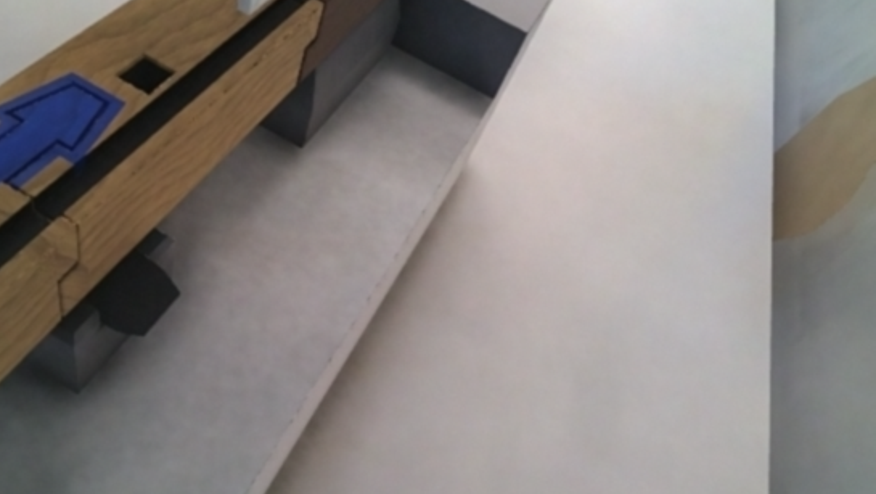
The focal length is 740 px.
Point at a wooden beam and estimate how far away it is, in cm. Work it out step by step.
Position in the image: (169, 86)
Edge pixels: (90, 25), (205, 176)
Apparent span = sqrt((205 - 90)^2 + (176 - 25)^2) = 190 px
True span ≈ 4.4 cm
Distance from the camera = focal length * true span / apparent span = 740 * 4.4 / 190 = 17.1 cm
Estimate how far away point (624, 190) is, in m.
0.407
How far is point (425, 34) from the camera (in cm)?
28.8
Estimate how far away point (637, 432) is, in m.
0.313
